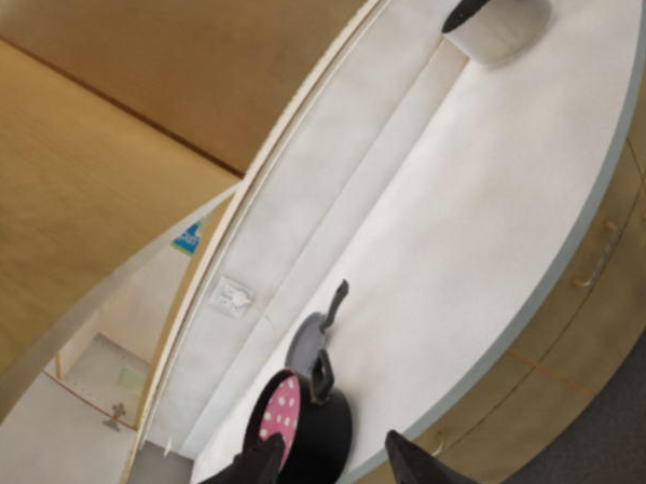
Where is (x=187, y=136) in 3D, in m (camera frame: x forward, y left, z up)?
(0.398, 0.214, 0.164)

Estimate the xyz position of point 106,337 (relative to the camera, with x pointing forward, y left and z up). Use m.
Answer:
(0.866, 0.850, -0.379)

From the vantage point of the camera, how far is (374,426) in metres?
0.36

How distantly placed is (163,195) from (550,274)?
15.29 inches

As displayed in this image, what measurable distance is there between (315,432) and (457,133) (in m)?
0.65

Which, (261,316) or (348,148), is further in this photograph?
(261,316)

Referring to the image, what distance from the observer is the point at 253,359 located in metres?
0.97

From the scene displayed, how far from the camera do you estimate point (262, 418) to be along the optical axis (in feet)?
1.73

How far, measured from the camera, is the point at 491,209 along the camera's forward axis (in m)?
0.38

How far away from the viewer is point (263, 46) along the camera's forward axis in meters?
0.36

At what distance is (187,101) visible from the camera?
380 millimetres

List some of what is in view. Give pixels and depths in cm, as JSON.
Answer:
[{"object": "grey stock pot", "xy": [514, 23], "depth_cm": 39.0}, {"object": "door", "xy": [229, 54], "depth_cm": 36.2}]

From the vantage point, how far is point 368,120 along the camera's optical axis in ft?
2.46

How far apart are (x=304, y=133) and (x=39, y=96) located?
2.102 feet

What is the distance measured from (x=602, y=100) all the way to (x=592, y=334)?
0.42 meters

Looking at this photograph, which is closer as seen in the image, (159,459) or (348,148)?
(348,148)

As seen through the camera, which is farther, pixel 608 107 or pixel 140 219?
pixel 608 107

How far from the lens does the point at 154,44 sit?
13.28 inches
